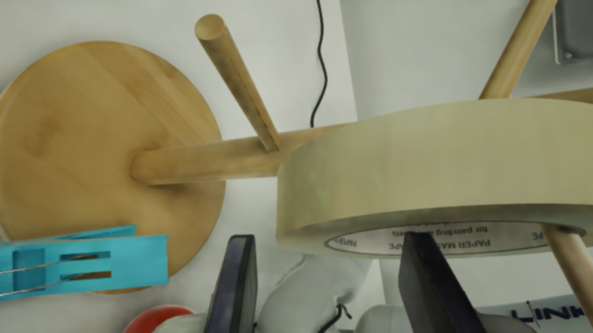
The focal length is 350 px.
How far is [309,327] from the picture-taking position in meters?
0.31

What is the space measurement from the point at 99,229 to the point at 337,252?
0.469ft

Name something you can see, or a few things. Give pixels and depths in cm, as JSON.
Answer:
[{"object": "blue clothes peg", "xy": [37, 270], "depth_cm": 16.0}]

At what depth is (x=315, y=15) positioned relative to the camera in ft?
1.63

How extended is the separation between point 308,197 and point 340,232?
0.054 ft

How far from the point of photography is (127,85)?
23.1 cm

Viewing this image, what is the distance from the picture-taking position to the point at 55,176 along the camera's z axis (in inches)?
7.52

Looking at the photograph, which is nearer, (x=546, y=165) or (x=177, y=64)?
(x=546, y=165)

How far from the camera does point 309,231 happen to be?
10.3cm

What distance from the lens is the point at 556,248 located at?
105 mm

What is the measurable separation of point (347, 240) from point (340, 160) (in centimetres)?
7.0

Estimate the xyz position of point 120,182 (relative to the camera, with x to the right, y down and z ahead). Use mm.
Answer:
(-110, 10, 222)

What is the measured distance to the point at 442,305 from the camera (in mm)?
76

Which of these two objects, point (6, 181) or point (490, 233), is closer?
point (490, 233)

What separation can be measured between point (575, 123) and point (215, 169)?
0.15 m

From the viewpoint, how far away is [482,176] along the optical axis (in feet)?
0.24

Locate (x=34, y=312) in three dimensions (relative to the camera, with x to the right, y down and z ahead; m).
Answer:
(-0.142, 0.079, 0.192)

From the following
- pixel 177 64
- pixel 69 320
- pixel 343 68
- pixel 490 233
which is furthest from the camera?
pixel 343 68
